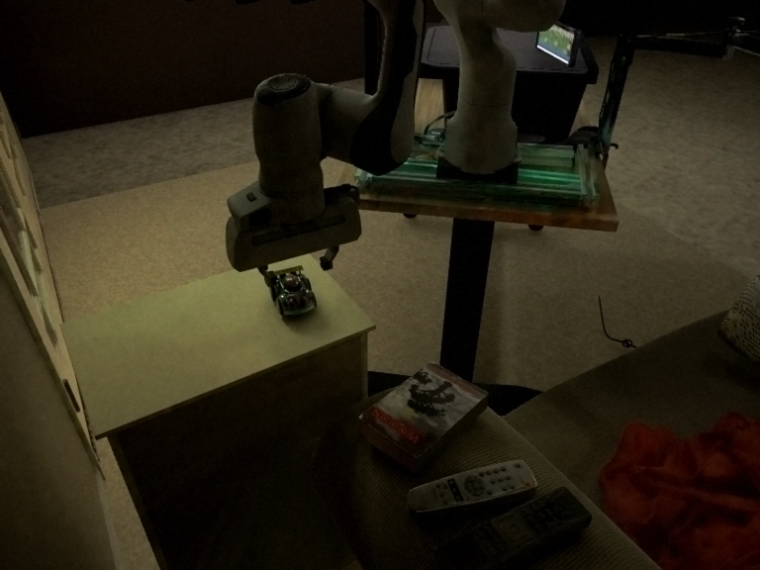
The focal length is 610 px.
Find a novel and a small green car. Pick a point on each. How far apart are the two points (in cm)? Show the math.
Novel: pixel (437, 393), depth ≈ 90.3 cm
Small green car: pixel (286, 290), depth ≈ 97.5 cm
Offset in the image plane ≈ 27.8 cm
Depth offset = 97.5 - 90.3 = 7.2 cm
Straight-line distance = √(offset in the image plane² + depth offset²) = √(27.8² + 7.2²) = 28.7 cm
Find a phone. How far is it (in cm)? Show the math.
Pixel: (566, 43)
Edges: (551, 57), (568, 24)
Apparent span = √((568 - 551)² + (57 - 24)²) = 37 px
Actual span ≈ 8.6 cm
Depth = focal length · actual span / apparent span = 610 · 8.6 / 37 = 141.8 cm
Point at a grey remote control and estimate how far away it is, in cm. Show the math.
Pixel: (470, 486)
Edges: (406, 506), (534, 475)
Apparent span = √((534 - 406)² + (506 - 475)²) = 132 px
Actual span ≈ 17.1 cm
Depth = focal length · actual span / apparent span = 610 · 17.1 / 132 = 79.0 cm
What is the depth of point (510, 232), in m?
2.57
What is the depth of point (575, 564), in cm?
70.7
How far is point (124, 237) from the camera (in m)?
2.52
